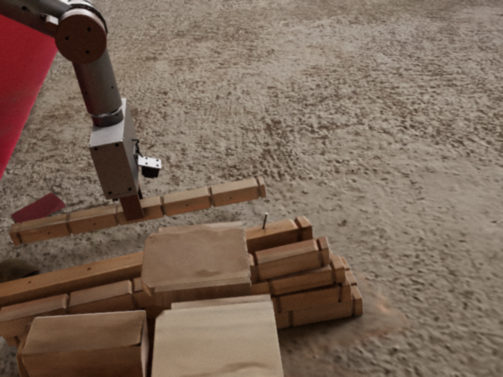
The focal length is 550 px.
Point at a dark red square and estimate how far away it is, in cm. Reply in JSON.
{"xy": [38, 208], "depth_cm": 97.4}
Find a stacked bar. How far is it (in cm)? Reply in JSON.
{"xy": [308, 277], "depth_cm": 62.8}
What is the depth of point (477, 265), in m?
0.71
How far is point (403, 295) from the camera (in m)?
0.68
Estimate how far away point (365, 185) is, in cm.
89.8
